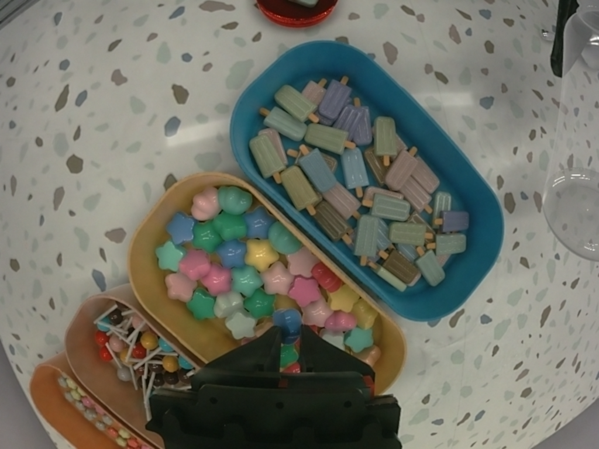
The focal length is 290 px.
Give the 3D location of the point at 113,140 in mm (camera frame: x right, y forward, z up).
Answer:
(-145, 191, 66)

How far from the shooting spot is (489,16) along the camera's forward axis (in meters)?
0.193

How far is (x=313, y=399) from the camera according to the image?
0.075 metres

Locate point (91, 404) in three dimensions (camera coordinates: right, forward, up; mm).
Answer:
(-212, 206, -184)

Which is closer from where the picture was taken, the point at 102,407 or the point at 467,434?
the point at 102,407

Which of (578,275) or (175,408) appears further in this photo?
(578,275)

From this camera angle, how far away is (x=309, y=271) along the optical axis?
0.628ft

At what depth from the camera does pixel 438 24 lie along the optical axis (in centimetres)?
19.3

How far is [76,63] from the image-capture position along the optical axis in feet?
0.598

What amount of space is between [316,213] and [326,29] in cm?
14.3

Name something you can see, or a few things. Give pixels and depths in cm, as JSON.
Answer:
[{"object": "star candy", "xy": [278, 281], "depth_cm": 18.9}, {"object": "ice lolly", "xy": [276, 164], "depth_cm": 18.5}]

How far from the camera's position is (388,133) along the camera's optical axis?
0.611ft

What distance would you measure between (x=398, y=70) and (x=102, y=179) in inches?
9.67

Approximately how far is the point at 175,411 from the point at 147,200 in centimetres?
16.4

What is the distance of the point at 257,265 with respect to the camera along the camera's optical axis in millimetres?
189

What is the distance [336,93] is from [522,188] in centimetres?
18.5

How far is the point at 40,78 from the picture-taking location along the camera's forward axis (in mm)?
180

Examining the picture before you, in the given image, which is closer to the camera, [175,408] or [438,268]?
[175,408]
